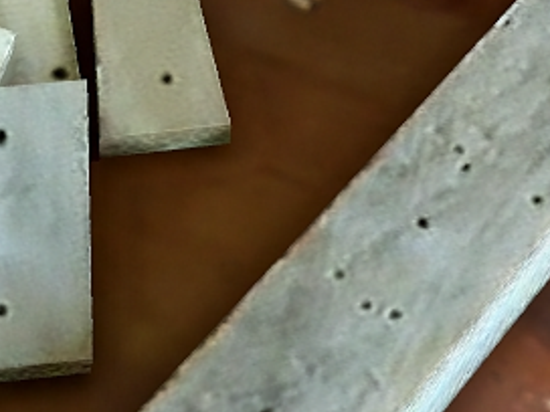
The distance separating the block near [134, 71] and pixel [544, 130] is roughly 4.1 in.
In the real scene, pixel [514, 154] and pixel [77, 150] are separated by 4.1 in, point to point.
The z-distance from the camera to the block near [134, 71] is 27.2 in.
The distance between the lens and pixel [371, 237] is 25.2 in.
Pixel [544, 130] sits 26.2 in from the camera.
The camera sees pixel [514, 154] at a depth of 25.9 in.
